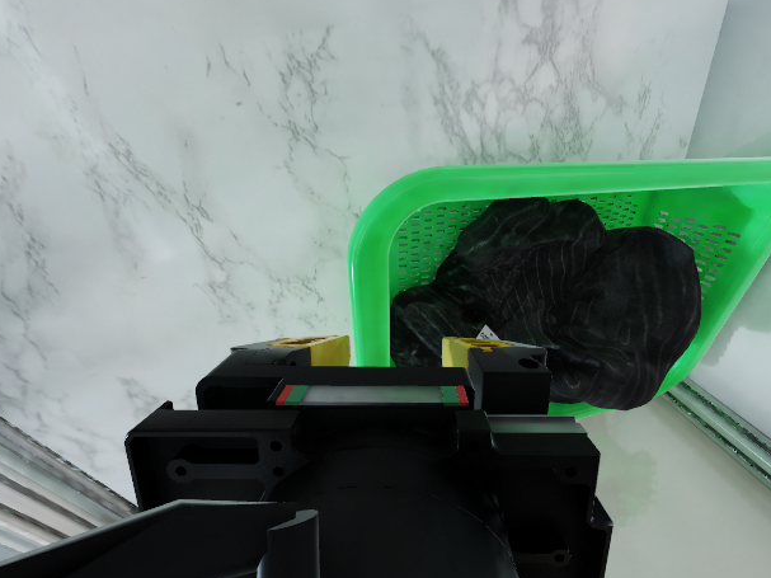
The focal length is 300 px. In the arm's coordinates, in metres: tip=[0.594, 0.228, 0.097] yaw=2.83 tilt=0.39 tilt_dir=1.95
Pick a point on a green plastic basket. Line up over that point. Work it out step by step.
Green plastic basket: at (766, 194)
Going straight down, the gripper lands at: (384, 312)
Error right in the picture ~ 0.325 m
Error up in the picture ~ 0.050 m
Picture right, in the arm's axes = (cos(yaw), sin(yaw)) = (cos(2.83), sin(2.83)) = (-0.952, 0.307)
Picture up, in the arm's axes = (-sin(yaw), cos(yaw)) = (-0.307, -0.952)
Move = error right * picture right + error up * picture up = 0.325 * (-0.952, 0.307) + 0.050 * (-0.307, -0.952) = (-0.325, 0.052) m
Target = tip + move = (0.594, 0.228) + (-0.325, 0.052) = (0.269, 0.280) m
Length of the move = sqrt((-0.325)**2 + 0.052**2) = 0.329 m
Lined up to begin with (within 0.02 m)? 0.329 >= 0.02, so no
